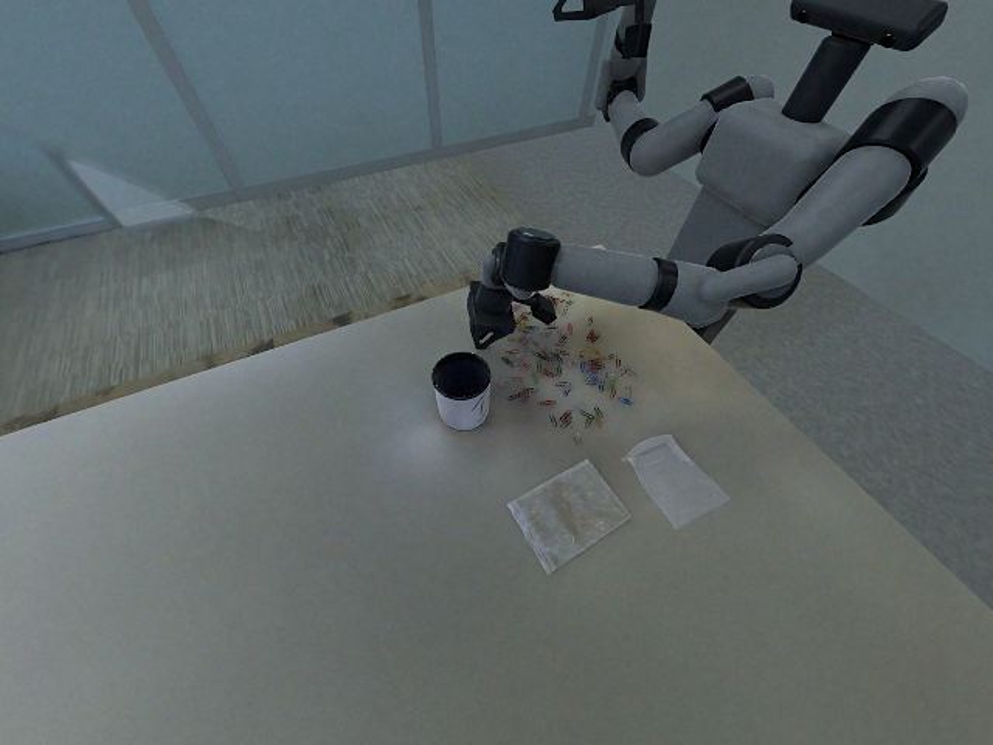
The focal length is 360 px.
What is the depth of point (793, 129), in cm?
55.0
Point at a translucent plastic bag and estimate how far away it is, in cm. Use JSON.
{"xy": [678, 478], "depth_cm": 51.8}
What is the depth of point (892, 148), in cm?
41.6
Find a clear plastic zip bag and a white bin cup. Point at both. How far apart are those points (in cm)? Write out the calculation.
Clear plastic zip bag: pixel (574, 506), depth ~ 51.5 cm
White bin cup: pixel (456, 412), depth ~ 52.9 cm
Offset in the image plane ~ 21.5 cm
Depth offset = 52.9 - 51.5 = 1.4 cm
Total distance = sqrt(offset in the image plane**2 + depth offset**2) = sqrt(21.5**2 + 1.4**2) = 21.5 cm
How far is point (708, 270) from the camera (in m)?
0.433
